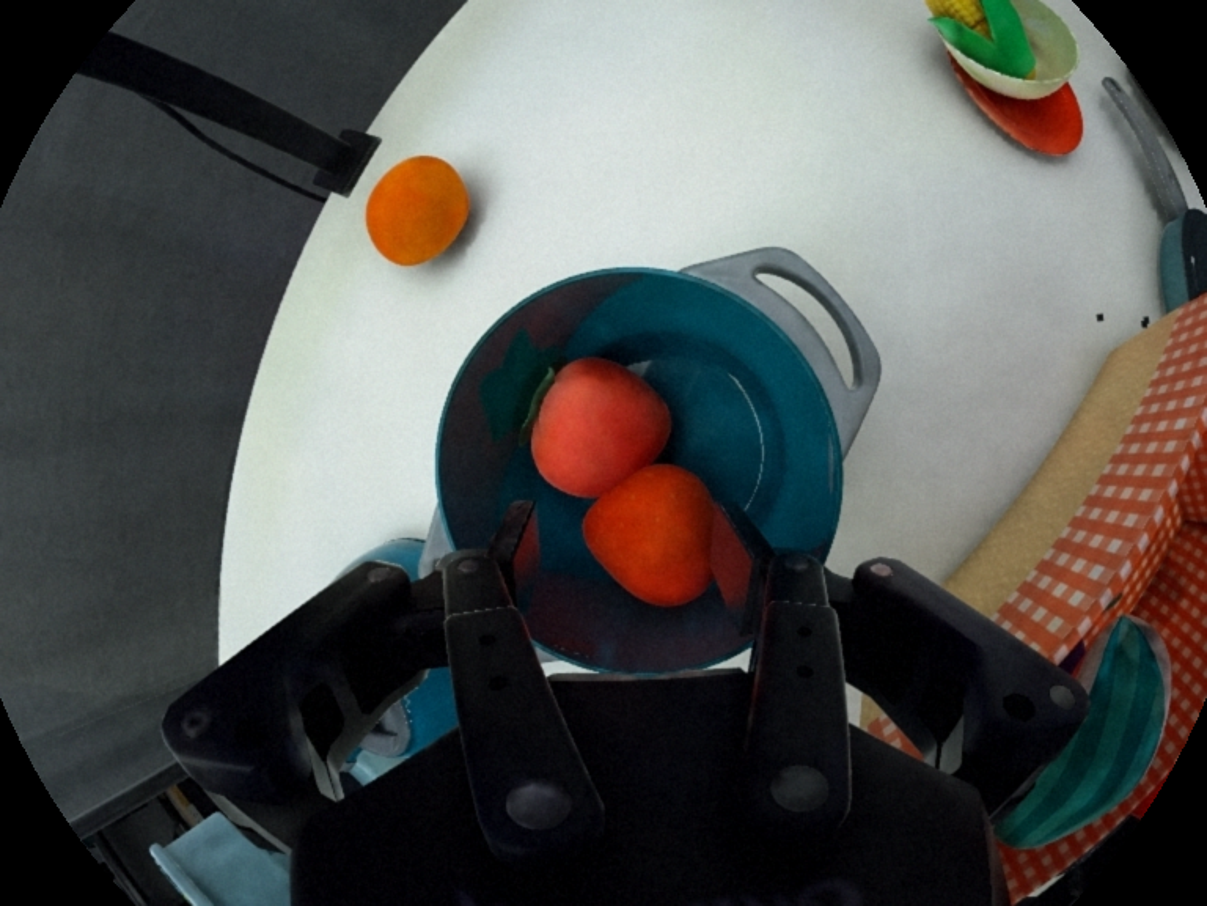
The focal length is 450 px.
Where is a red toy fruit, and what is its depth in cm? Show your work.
Position in the image: (646, 537)
Edges: (616, 487), (711, 583)
Apparent span = √((711 - 616)² + (583 - 487)²) = 135 px
True span ≈ 4.7 cm
Depth = focal length · true span / apparent span = 450 · 4.7 / 135 = 15.7 cm
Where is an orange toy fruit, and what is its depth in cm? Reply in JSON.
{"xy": [410, 192], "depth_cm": 16.8}
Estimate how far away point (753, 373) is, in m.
0.169
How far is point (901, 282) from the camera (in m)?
0.157
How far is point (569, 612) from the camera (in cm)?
14.7
